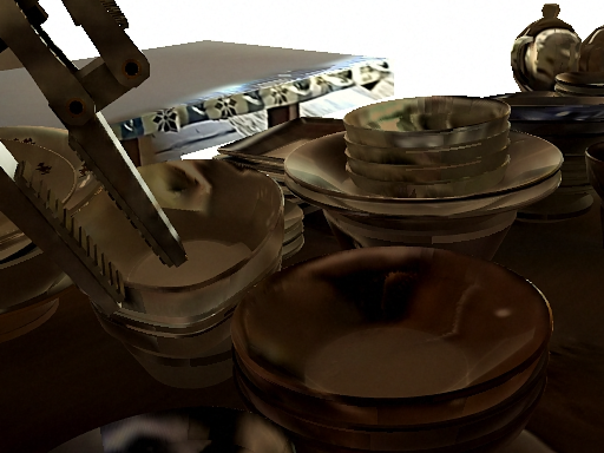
What's the distance to the brown bowl at 291,335 from the camera position? -> About 0.356m.
What's the distance to the spot at 519,137 from the camera position? -> About 0.585m.
What's the distance to the spot at 584,123 from the camera position? -> About 0.595m.
What's the distance to the spot at 596,61 from the camera position? -> About 1.030m.
